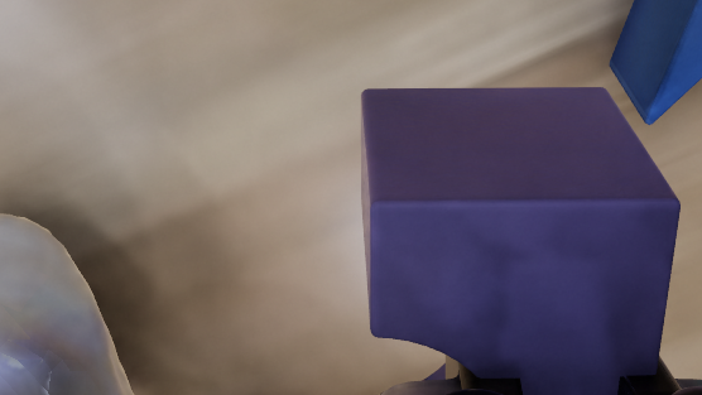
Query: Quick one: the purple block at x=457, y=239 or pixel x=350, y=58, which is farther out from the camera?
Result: Pixel x=350, y=58 is more distant.
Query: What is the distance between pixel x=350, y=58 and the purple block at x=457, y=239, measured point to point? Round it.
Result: That's roughly 6 inches.
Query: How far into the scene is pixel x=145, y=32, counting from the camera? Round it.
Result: Close to 11 inches.
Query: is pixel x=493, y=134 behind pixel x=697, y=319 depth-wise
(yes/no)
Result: No
